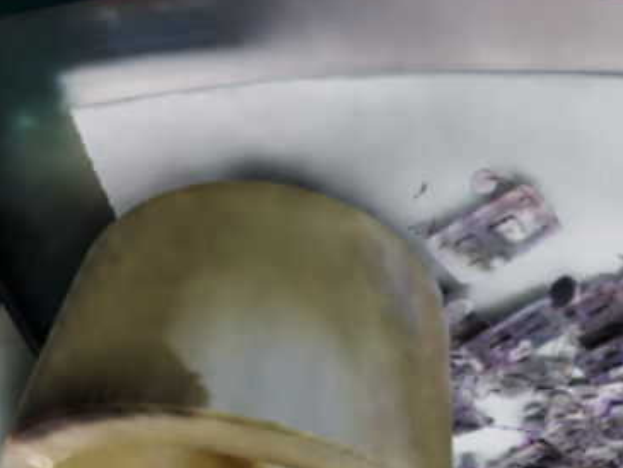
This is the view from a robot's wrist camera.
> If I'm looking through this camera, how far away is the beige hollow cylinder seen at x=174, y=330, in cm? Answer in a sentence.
From the viewpoint of this photo, the beige hollow cylinder seen at x=174, y=330 is 8.5cm away.
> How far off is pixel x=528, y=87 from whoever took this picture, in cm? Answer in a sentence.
The distance between the lens and pixel x=528, y=87 is 9.6cm.
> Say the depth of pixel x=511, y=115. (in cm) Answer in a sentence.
In this image, the depth of pixel x=511, y=115 is roughly 10.0cm.
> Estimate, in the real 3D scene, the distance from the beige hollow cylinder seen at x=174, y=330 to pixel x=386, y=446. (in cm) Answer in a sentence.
The real-world distance between the beige hollow cylinder seen at x=174, y=330 and pixel x=386, y=446 is approximately 3.5cm.
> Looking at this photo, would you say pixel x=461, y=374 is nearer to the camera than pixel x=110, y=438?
No.
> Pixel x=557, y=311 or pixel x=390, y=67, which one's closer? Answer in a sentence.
Comparing how far pixel x=390, y=67 and pixel x=557, y=311 are from the camera, the nearer is pixel x=390, y=67.
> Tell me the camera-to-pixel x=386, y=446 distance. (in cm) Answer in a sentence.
Seen from the camera, pixel x=386, y=446 lies at a depth of 8.2cm.
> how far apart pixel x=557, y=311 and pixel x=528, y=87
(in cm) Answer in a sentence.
The distance of pixel x=557, y=311 from pixel x=528, y=87 is about 5.4cm.
